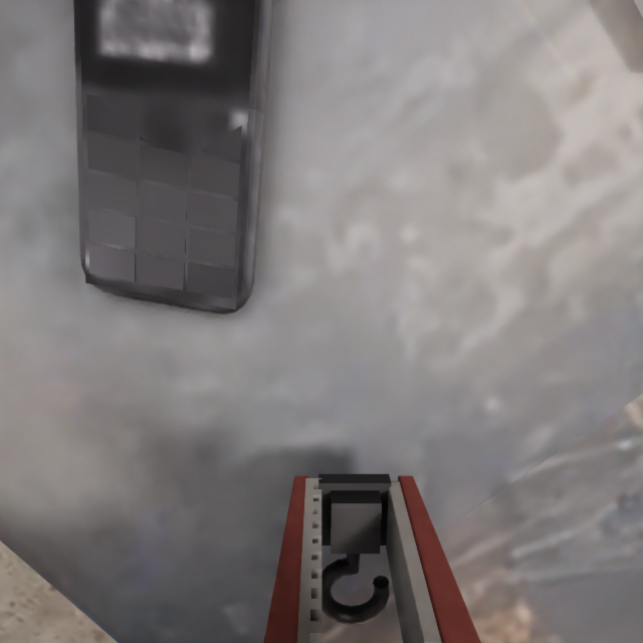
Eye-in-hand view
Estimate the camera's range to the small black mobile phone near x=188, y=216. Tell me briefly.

Depth: 0.110 m.

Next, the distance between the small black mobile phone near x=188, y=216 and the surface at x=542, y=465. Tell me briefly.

0.137 m

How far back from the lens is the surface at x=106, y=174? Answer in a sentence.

It's roughly 0.108 m from the lens.

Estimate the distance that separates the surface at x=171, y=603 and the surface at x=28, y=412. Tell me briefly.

0.086 m or so.

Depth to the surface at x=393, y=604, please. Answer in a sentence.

The surface at x=393, y=604 sits about 0.151 m away.

